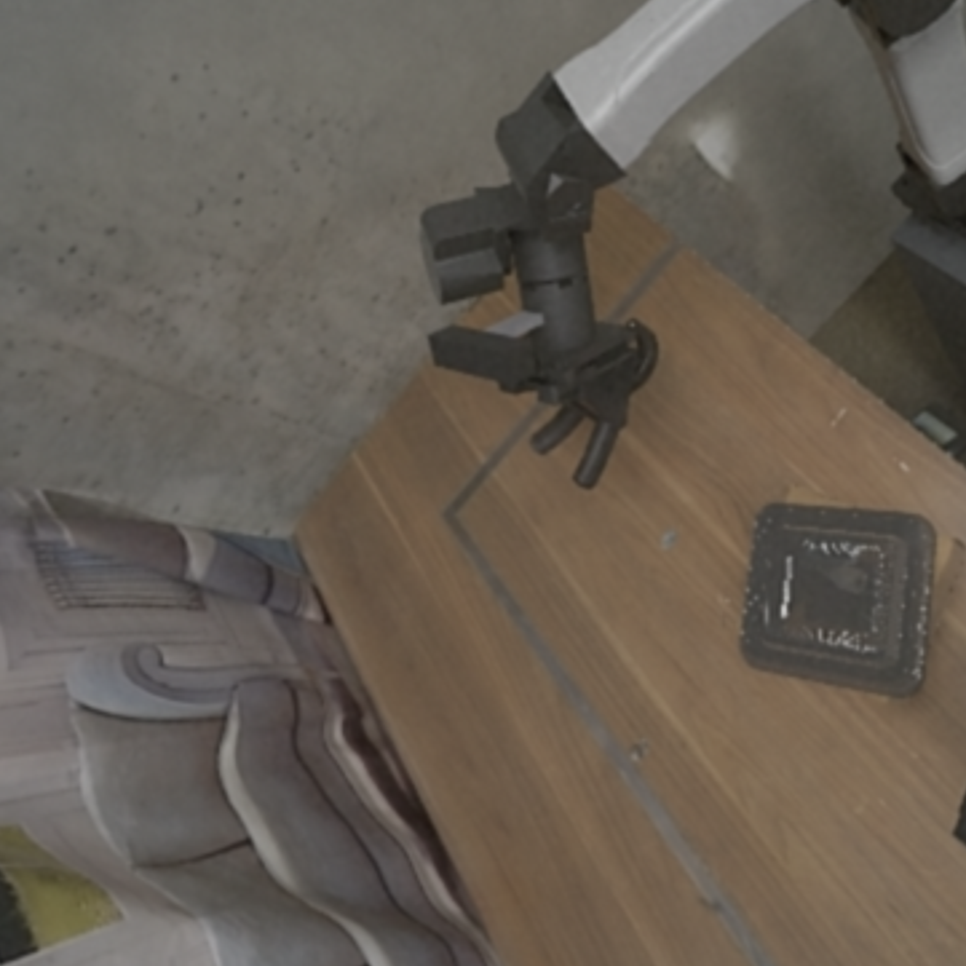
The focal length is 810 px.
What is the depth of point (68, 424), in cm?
100.1
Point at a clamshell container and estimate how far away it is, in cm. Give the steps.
Pixel: (865, 611)
Endpoints: (747, 589), (930, 612)
Size in the image = sqrt((930 - 747)^2 + (612 - 589)^2) = 184 px
True size: about 15.0 cm
Depth = focal length * true size / size in the image = 810 * 15.0 / 184 = 66.0 cm
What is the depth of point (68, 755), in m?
0.786
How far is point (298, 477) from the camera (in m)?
1.269
